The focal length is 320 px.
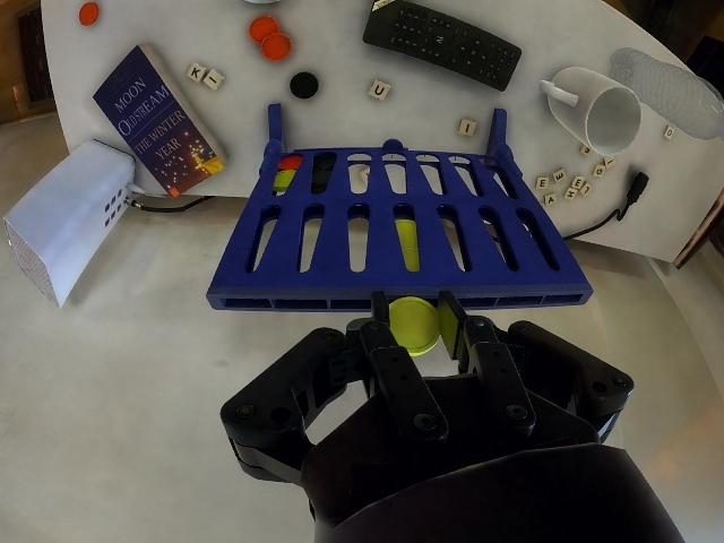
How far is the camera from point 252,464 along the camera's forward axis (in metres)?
0.078

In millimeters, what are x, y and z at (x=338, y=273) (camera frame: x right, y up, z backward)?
(-14, -1, -194)

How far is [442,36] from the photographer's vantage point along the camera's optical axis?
245 millimetres

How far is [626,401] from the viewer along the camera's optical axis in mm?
74

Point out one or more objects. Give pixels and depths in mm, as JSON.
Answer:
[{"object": "black remote control", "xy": [471, 54], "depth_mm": 256}, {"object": "clear plastic water bottle", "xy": [645, 71], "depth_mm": 195}, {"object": "black chip", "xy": [300, 85], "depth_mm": 302}, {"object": "blue gameboard", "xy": [532, 274], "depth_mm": 192}, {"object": "white mug", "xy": [586, 98], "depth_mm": 220}, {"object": "book", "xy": [183, 138], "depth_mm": 316}]

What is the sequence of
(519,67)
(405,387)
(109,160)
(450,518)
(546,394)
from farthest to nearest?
(109,160)
(519,67)
(546,394)
(405,387)
(450,518)

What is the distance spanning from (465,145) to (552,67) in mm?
153

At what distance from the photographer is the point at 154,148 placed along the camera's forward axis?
1.055 ft

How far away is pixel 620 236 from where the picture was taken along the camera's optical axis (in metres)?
0.454

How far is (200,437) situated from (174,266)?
0.230m

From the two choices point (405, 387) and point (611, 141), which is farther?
point (611, 141)

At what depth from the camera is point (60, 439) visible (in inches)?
7.31

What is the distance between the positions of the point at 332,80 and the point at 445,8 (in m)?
0.148

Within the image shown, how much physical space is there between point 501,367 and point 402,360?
0.031 m

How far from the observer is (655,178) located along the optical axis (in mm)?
358

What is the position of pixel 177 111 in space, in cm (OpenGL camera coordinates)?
(-21.1, 18.3, -29.0)

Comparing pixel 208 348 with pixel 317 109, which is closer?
pixel 208 348

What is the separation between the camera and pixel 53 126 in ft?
2.200
